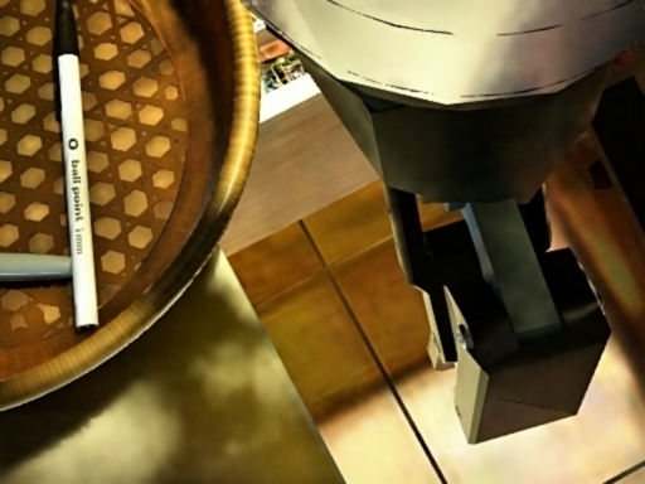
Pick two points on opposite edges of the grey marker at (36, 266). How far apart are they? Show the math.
Actual size ~ 1.0 cm
Opposite edges: (36, 253), (36, 279)
Size in the image = 279 - 253 = 26 px
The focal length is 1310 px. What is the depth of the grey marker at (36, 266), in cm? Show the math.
Depth = focal length * actual size / size in the image = 1310 * 1.0 / 26 = 50.4 cm
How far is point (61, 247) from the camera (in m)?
0.522
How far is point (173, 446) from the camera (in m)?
0.502
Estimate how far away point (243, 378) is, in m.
0.509
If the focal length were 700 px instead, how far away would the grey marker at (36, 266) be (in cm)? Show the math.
Depth = focal length * actual size / size in the image = 700 * 1.0 / 26 = 26.9 cm
